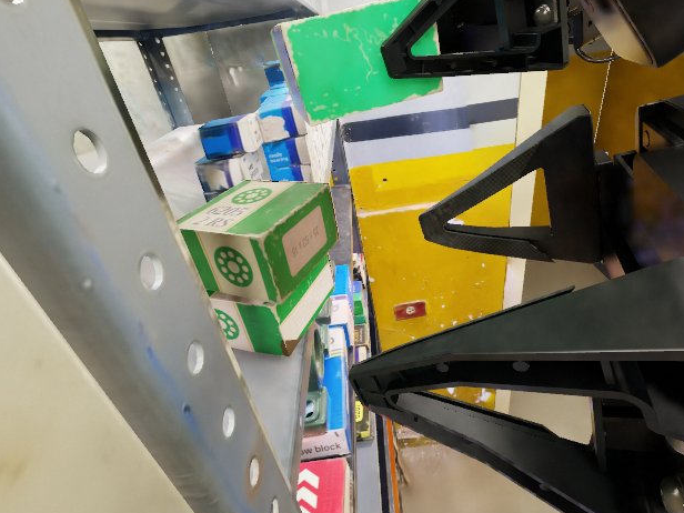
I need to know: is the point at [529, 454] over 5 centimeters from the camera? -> yes
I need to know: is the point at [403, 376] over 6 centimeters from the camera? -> yes
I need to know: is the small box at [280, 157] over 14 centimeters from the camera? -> yes
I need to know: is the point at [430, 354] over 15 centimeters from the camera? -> no
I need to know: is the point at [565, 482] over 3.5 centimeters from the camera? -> yes
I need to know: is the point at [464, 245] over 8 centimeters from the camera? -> yes
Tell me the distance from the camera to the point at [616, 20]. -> about 7.7 centimeters
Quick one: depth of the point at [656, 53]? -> about 7.1 centimeters
